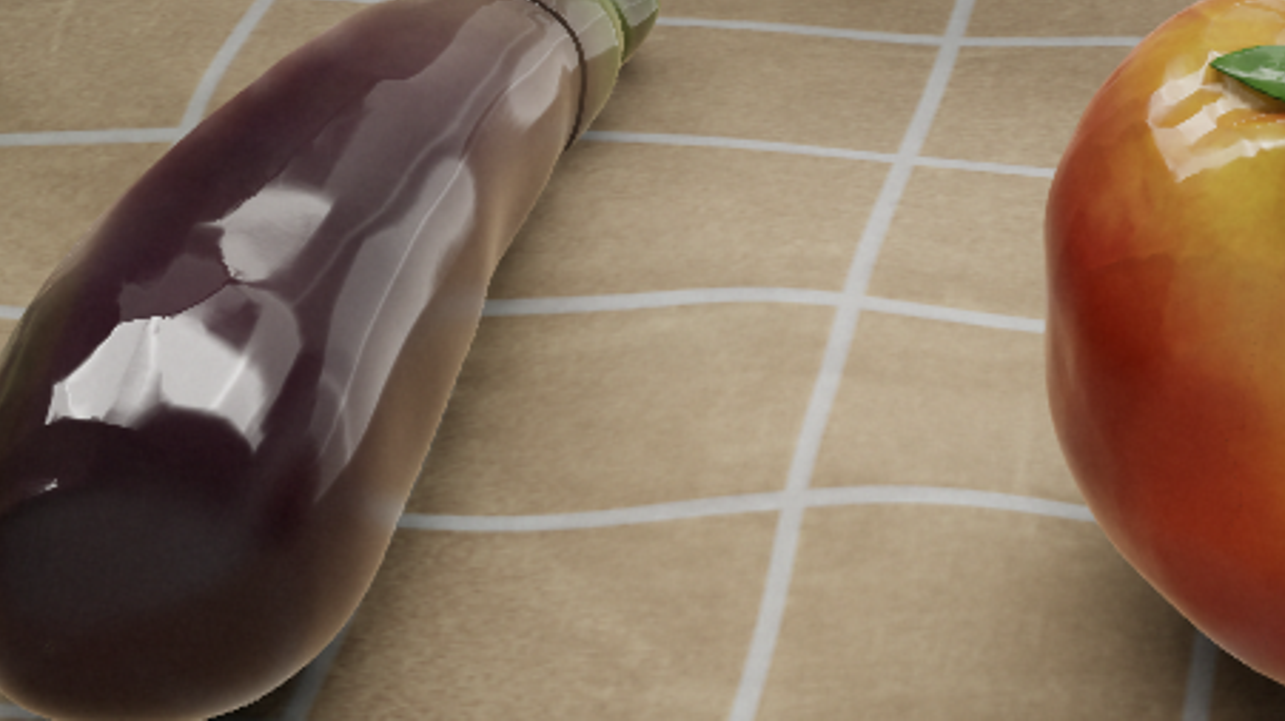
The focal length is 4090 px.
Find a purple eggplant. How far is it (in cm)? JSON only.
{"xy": [112, 485], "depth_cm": 40.1}
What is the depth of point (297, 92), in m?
0.470
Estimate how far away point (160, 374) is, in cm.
41.0
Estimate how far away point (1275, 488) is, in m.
0.387
